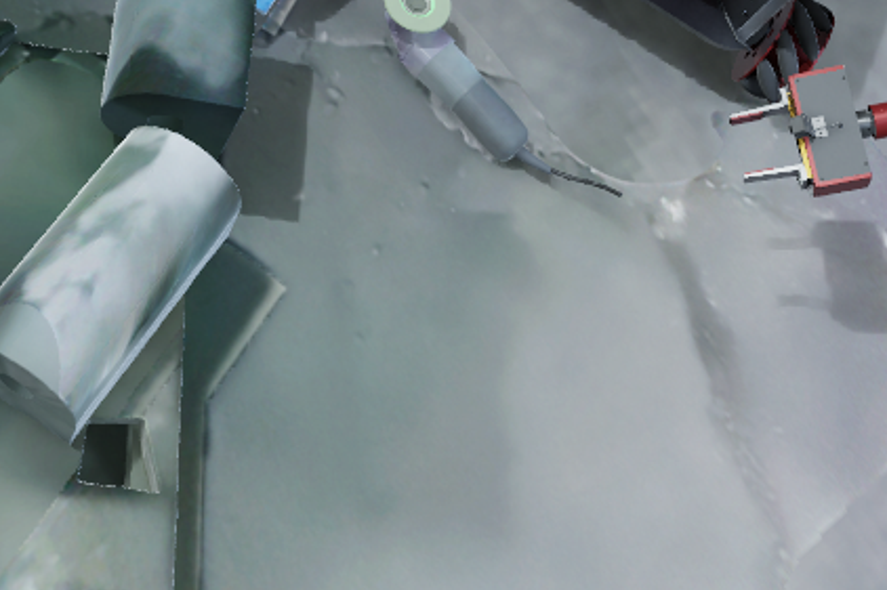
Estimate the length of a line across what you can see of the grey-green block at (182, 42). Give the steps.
Physical span ≈ 17.5 cm
Endpoints: (111, 32), (251, 53)
Span in pixels = √((251 - 111)² + (53 - 32)²) = 142 px
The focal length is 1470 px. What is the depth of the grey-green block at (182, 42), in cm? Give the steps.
Distance from the camera = focal length · physical span / span in pixels = 1470 · 17.5 / 142 = 181.2 cm
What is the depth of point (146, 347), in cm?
177.8
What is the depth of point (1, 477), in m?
1.666
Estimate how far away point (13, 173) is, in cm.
179.5
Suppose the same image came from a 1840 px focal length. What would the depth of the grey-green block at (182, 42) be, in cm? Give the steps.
Distance from the camera = focal length · physical span / span in pixels = 1840 · 17.5 / 142 = 226.8 cm
